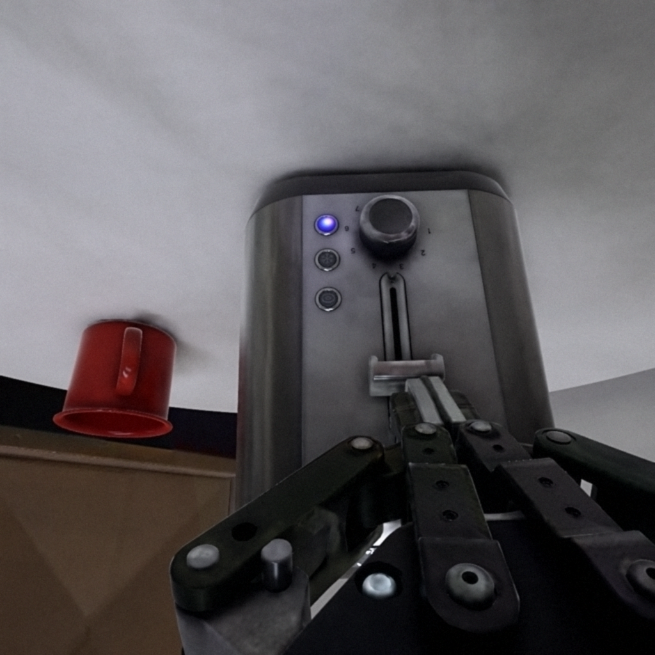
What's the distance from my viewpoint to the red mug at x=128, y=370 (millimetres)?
345 millimetres
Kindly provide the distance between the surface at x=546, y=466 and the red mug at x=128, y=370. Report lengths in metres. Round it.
0.32 metres
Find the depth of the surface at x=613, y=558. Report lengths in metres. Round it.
0.07 metres
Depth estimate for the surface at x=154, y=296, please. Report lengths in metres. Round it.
0.36 metres
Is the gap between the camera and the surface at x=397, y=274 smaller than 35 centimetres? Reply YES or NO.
YES
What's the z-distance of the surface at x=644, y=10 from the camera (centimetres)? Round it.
17 centimetres
